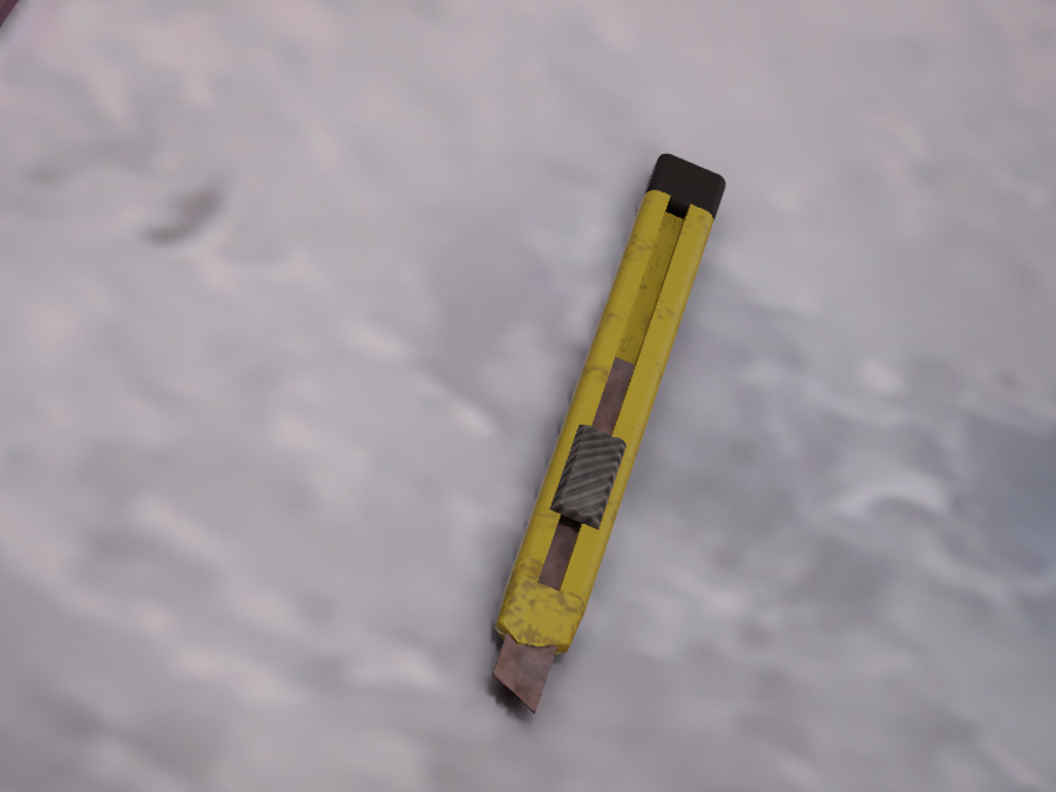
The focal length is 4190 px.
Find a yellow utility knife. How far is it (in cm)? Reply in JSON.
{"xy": [671, 246], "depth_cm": 76.7}
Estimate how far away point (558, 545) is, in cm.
71.0
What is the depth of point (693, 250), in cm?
76.3
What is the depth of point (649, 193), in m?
0.77
